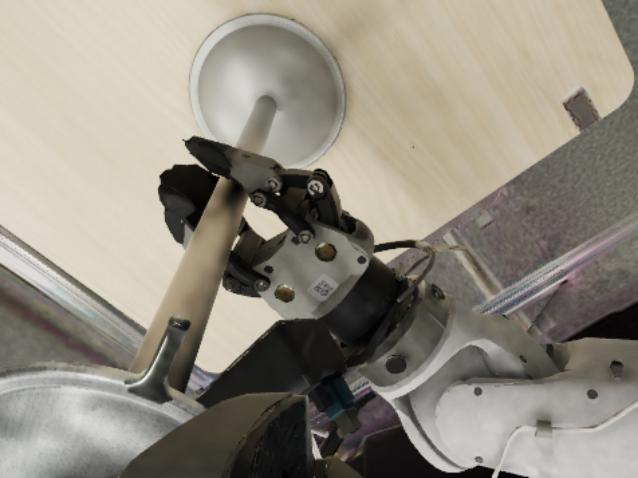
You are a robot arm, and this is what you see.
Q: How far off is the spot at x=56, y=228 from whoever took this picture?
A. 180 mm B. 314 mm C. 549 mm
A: C.
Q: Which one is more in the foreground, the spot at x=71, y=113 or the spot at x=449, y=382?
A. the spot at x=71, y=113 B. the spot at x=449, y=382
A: B.
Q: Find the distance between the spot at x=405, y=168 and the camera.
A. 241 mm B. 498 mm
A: B.
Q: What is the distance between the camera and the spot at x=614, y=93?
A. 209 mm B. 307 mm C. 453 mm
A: C.
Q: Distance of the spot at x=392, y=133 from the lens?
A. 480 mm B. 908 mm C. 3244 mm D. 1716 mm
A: A.
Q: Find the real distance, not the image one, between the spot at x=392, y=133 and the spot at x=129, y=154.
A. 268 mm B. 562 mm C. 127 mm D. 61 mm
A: A.
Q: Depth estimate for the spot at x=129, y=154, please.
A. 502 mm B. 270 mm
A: A.
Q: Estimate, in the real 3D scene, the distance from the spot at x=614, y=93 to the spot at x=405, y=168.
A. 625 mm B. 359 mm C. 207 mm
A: C.
